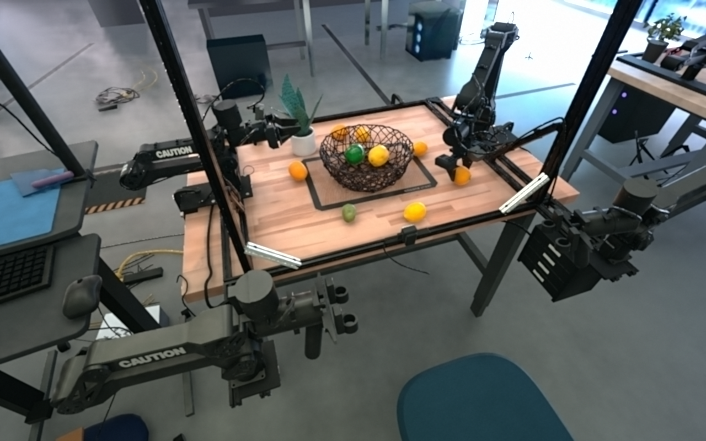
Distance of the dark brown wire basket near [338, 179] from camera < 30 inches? no
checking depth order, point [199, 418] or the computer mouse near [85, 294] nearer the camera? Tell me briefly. Looks like the computer mouse near [85, 294].
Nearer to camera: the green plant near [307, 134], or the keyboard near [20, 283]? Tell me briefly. The keyboard is nearer.
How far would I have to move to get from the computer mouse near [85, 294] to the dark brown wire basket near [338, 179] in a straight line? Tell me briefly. Close to 26.9 inches.
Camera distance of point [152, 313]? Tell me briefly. It's 62.2 inches away.
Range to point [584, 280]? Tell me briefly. Close to 36.8 inches.
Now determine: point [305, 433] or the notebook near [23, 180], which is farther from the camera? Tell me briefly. The more distant is point [305, 433].
